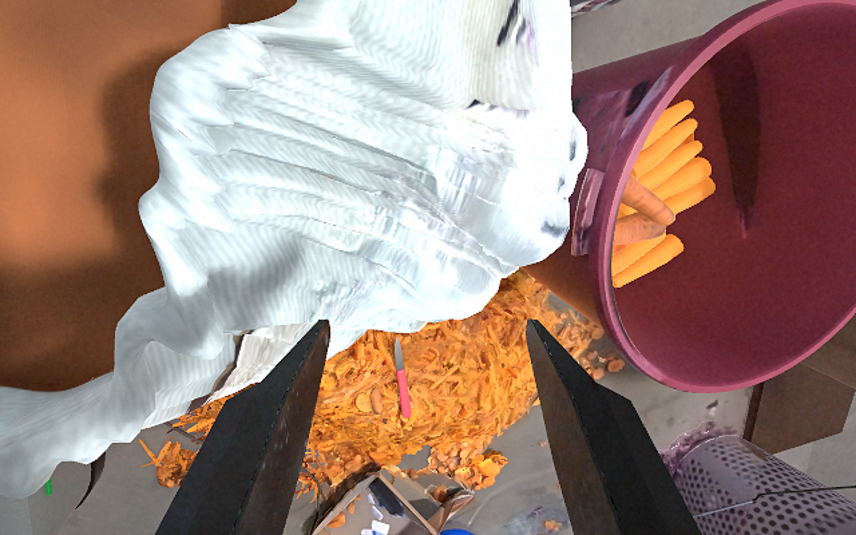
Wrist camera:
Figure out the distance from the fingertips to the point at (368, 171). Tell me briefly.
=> The point at (368, 171) lies roughly 11.5 cm from the fingertips.
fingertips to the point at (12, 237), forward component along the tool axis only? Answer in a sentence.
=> Along where the gripper points, the separation between its tips and the point at (12, 237) is 5.7 cm.
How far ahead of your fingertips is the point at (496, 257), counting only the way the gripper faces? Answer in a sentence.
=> Looking down the gripper's axis, the fingertips are behind the point at (496, 257) by 16.1 cm.
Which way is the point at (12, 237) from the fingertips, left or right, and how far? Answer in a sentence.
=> Relative to the jaws, the side-to-side position of the point at (12, 237) is 17.0 cm to the left.
